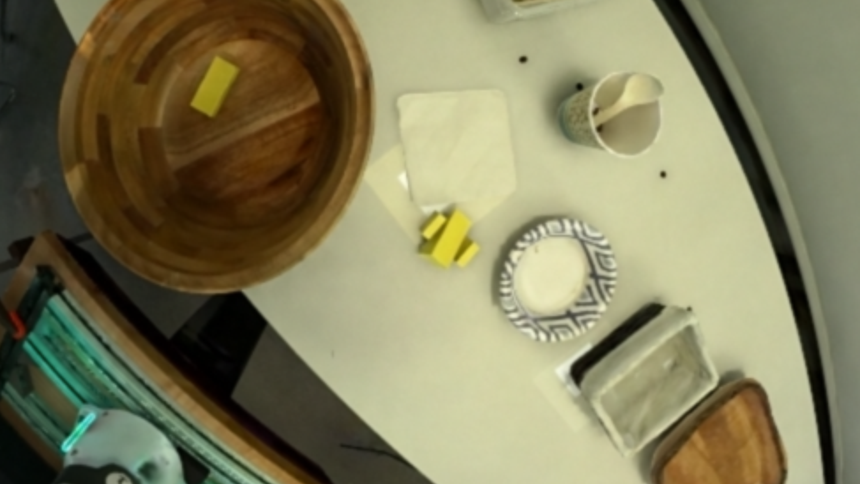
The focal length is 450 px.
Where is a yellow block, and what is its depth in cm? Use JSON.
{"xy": [211, 103], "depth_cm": 42.7}
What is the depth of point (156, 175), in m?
0.419
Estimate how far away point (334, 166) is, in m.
0.425
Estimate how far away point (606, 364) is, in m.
0.516
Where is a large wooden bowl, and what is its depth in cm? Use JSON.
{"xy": [138, 53], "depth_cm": 36.3}
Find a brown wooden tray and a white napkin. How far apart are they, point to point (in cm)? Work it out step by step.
Brown wooden tray: at (747, 456), depth ~ 67.5 cm
White napkin: at (442, 158), depth ~ 50.7 cm
Offset in the image plane ~ 83.6 cm
Depth offset = 67.5 - 50.7 = 16.8 cm
Straight-line distance = sqrt(offset in the image plane**2 + depth offset**2) = sqrt(83.6**2 + 16.8**2) = 85.3 cm
